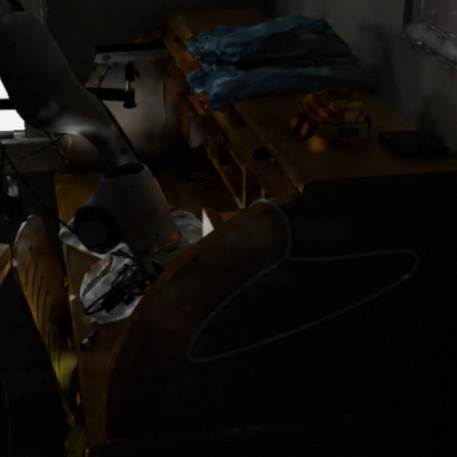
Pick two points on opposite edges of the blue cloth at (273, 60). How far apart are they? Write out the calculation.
Physical span ≈ 31.9 cm
Opposite edges: (188, 73), (351, 50)
Apparent span = √((351 - 188)² + (73 - 50)²) = 165 px
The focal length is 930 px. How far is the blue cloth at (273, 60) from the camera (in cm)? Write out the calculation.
Depth = focal length · physical span / apparent span = 930 · 31.9 / 165 = 179.8 cm
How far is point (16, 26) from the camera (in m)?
1.45
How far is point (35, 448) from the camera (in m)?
2.70
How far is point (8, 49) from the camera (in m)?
1.45
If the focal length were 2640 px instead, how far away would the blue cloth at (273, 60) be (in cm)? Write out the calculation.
Depth = focal length · physical span / apparent span = 2640 · 31.9 / 165 = 510.4 cm
